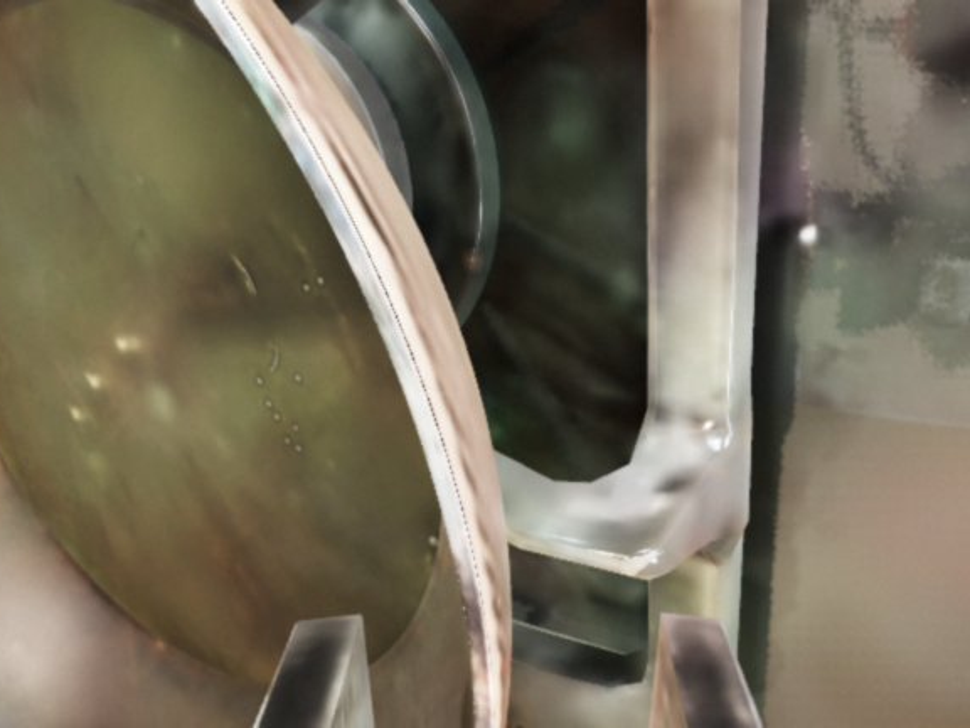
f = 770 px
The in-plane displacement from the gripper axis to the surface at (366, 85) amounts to 3 cm left and 6 cm up.
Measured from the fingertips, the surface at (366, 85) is 12 cm away.
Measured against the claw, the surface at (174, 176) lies left.
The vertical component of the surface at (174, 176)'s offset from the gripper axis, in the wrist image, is 4 cm up.
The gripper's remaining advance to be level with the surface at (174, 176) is 6 cm.
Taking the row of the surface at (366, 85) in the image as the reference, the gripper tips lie below it.
